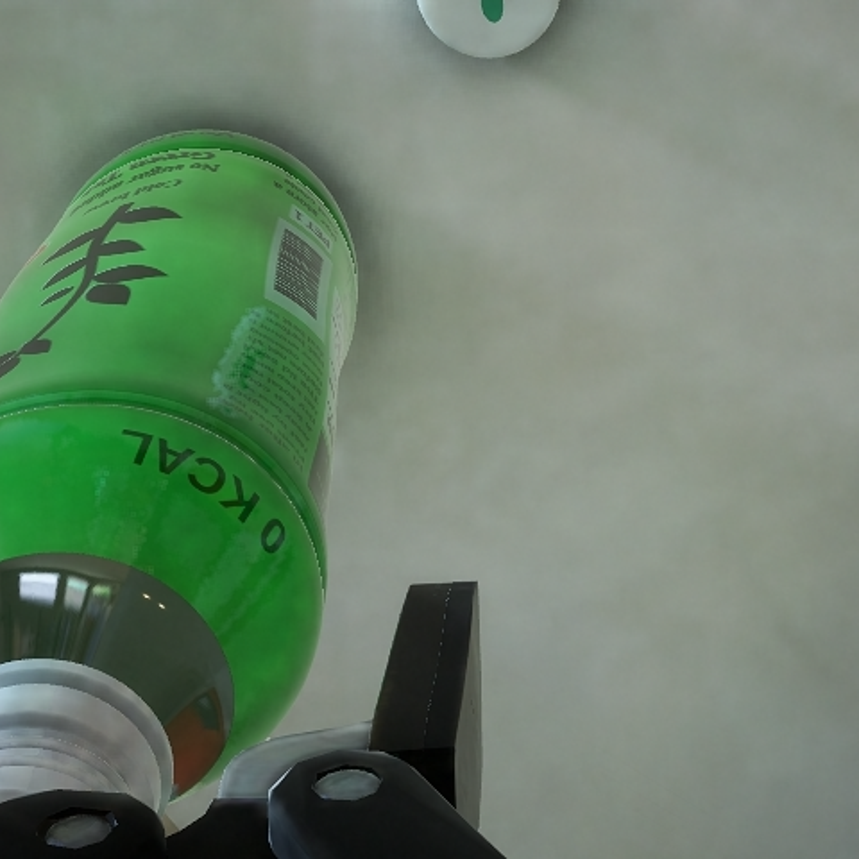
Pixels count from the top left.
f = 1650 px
tcp to the green tea bottle @ (4, 607) along the approach axis, how far
Report lengths in centimeters. Answer in a sentence.
Only counting the approach direction, the green tea bottle @ (4, 607) is forward of the fingertip plane by 4.3 centimeters.
tcp to the point at (224, 317) along the approach axis, how far
Report lengths in centimeters. Answer in a sentence.
Only counting the approach direction, the point at (224, 317) is forward of the fingertip plane by 11.0 centimeters.
tcp to the point at (238, 627) along the approach axis, how far
Report lengths in centimeters. Answer in a sentence.
Only counting the approach direction, the point at (238, 627) is forward of the fingertip plane by 5.3 centimeters.
tcp to the point at (24, 346) along the approach axis, how far
Report lengths in centimeters. Answer in a sentence.
Only counting the approach direction, the point at (24, 346) is forward of the fingertip plane by 10.0 centimeters.
Tell me which way, left or right, the TCP should go for the green tea bottle @ (4, 607). Answer in a sentence.
To center on the green tea bottle @ (4, 607), the arm must translate left.
Tell me the horizontal and vertical moves to align the end effector with the point at (224, 317). Report lengths in centimeters. Answer in a sentence.
In the plane perpendicular to the gripper's axis, the tool must move to align with the point at (224, 317) by 7.3 centimeters to the left and 0.9 centimeters up.
